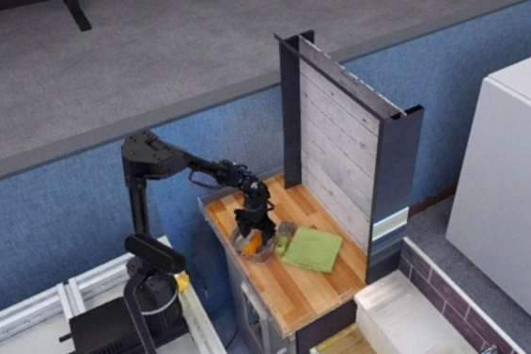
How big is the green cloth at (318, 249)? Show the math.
Actual span ≈ 10.8 cm
Opposite edges: (290, 242), (336, 255)
Apparent span = √((336 - 290)² + (255 - 242)²) = 48 px
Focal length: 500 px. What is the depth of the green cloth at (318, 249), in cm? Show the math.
Distance = focal length · actual span / apparent span = 500 · 10.8 / 48 = 112.5 cm
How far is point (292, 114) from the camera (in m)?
1.134
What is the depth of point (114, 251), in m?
1.238
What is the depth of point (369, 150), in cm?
93.4
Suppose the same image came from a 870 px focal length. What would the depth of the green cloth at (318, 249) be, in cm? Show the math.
Distance = focal length · actual span / apparent span = 870 · 10.8 / 48 = 195.8 cm
